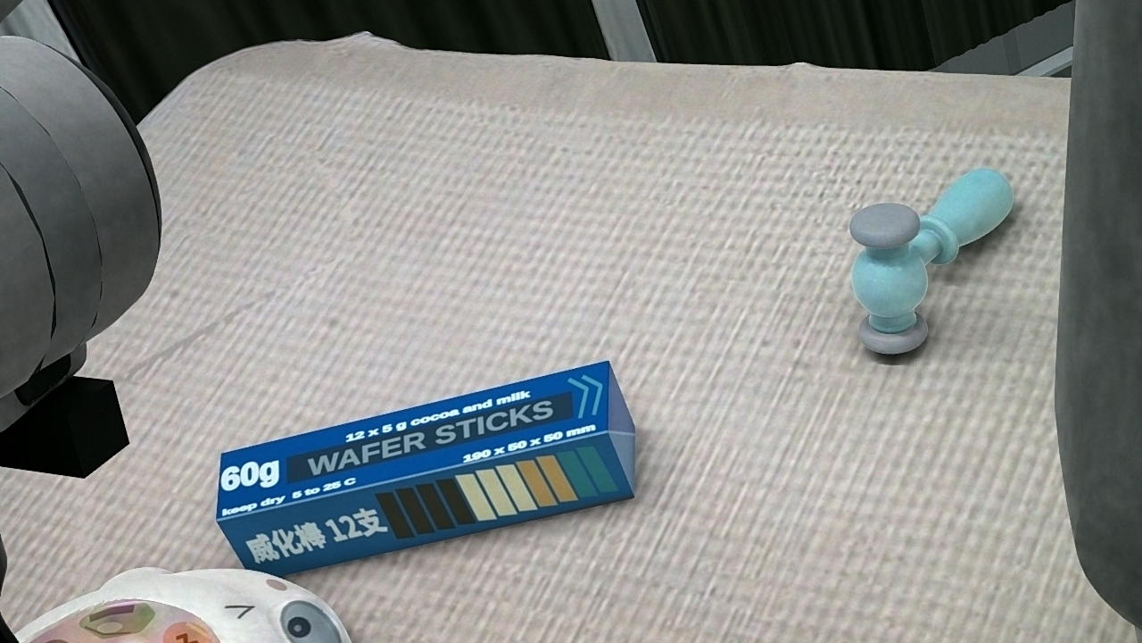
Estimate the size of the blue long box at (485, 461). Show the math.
True size ≈ 21.4 cm
Endpoints: (218, 525), (634, 426)
Size in the image = √((634 − 218)² + (525 − 426)²) = 428 px
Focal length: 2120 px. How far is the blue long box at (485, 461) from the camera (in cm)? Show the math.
Distance = focal length × true size ÷ size in the image = 2120 × 21.4 ÷ 428 = 106.0 cm
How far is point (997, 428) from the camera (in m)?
1.019
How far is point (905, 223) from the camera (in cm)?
103.2
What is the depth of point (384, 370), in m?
1.181
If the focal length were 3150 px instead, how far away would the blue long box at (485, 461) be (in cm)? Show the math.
Distance = focal length × true size ÷ size in the image = 3150 × 21.4 ÷ 428 = 157.5 cm
